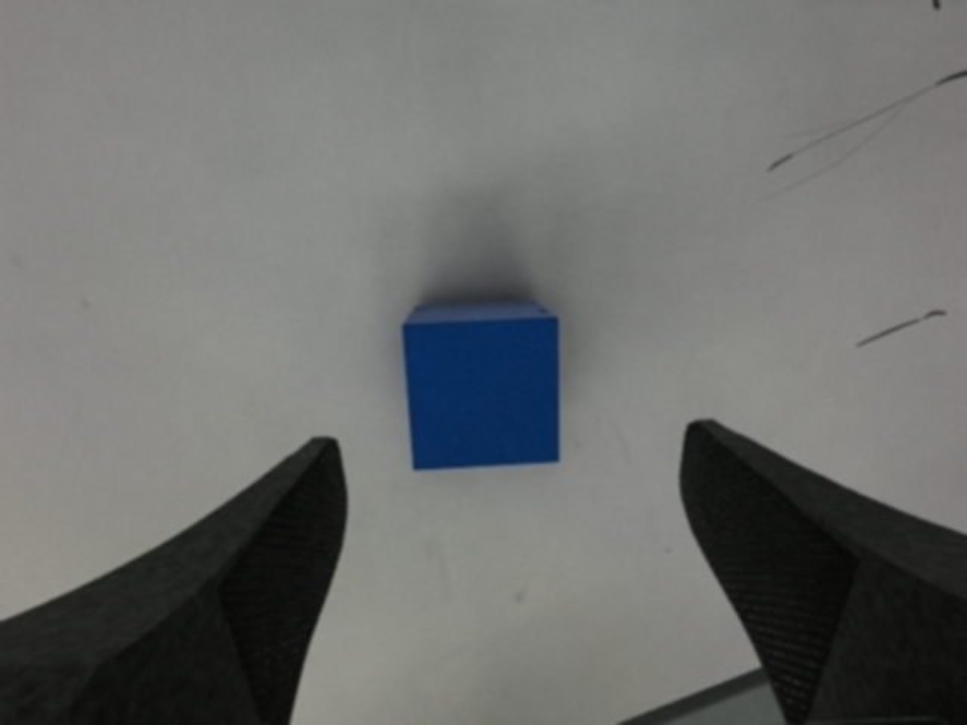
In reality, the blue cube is 49 mm wide.
